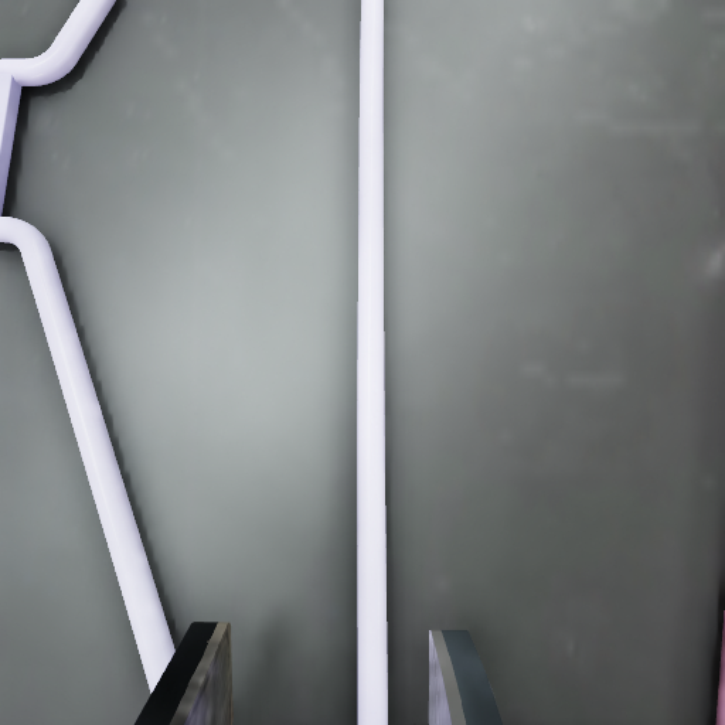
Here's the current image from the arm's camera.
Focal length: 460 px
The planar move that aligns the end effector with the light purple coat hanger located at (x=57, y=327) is seven centimetres to the left and seven centimetres up.
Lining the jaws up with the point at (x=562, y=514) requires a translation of six centimetres to the right and two centimetres up.
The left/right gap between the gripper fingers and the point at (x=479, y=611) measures three centimetres to the right.
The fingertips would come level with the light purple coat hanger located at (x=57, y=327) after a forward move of four centimetres.
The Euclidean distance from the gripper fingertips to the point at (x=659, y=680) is eight centimetres.
